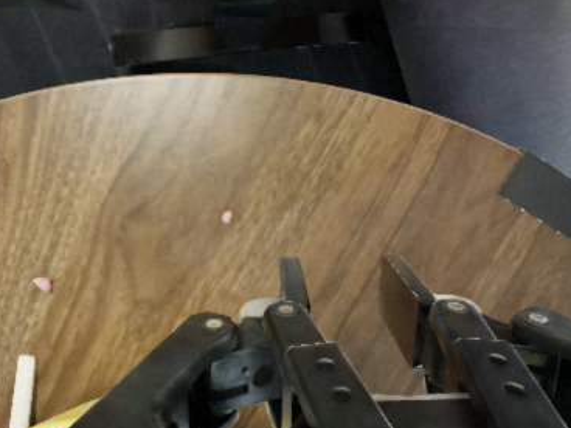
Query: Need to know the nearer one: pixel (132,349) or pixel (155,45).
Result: pixel (132,349)
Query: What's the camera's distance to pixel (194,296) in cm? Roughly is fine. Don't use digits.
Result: twenty-seven centimetres
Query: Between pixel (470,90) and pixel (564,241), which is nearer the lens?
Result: pixel (564,241)
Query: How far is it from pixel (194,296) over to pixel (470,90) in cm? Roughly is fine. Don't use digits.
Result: eighty-three centimetres
